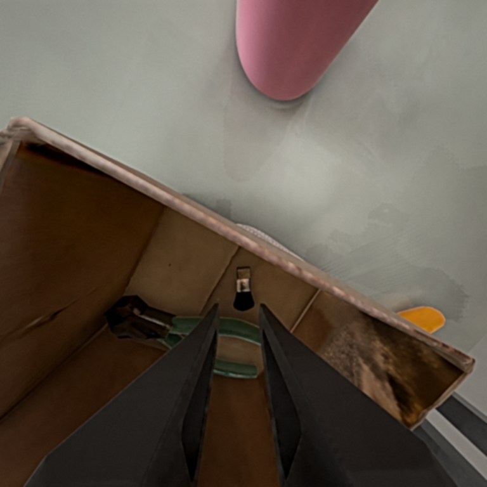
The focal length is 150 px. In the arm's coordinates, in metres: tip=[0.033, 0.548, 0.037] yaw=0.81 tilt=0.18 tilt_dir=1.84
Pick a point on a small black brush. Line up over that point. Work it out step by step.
Small black brush: at (244, 289)
Going straight down, the gripper lands at: (235, 287)
Gap right in the image ~ 0.008 m
Gap up in the image ~ -0.001 m
Image right, in the arm's axes = (cos(yaw), sin(yaw)) = (cos(0.81), sin(0.81)) = (0.689, 0.724)
Image up, in the arm's axes = (-sin(yaw), cos(yaw)) = (-0.724, 0.689)
Move = gap right * image right + gap up * image up = 0.008 * (0.689, 0.724) + (-0.001) * (-0.724, 0.689) = (0.006, 0.005) m
Target = tip + move = (0.033, 0.548) + (0.006, 0.005) = (0.039, 0.553) m
Length of the move = sqrt(0.006**2 + 0.005**2) = 0.008 m
Lined up to begin with (within 0.02 m)? 0.008 < 0.02, so yes
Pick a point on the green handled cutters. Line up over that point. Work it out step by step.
Green handled cutters: at (140, 314)
Going straight down, the gripper lands at: (235, 287)
Gap right in the image ~ -0.071 m
Gap up in the image ~ -0.011 m
Image right, in the arm's axes = (cos(yaw), sin(yaw)) = (cos(0.81), sin(0.81)) = (0.689, 0.724)
Image up, in the arm's axes = (-sin(yaw), cos(yaw)) = (-0.724, 0.689)
Move = gap right * image right + gap up * image up = -0.071 * (0.689, 0.724) + (-0.011) * (-0.724, 0.689) = (-0.041, -0.059) m
Target = tip + move = (0.033, 0.548) + (-0.041, -0.059) = (-0.008, 0.489) m
Length of the move = sqrt((-0.041)**2 + (-0.059)**2) = 0.072 m
Lined up to begin with (within 0.02 m)? 0.072 >= 0.02, so no
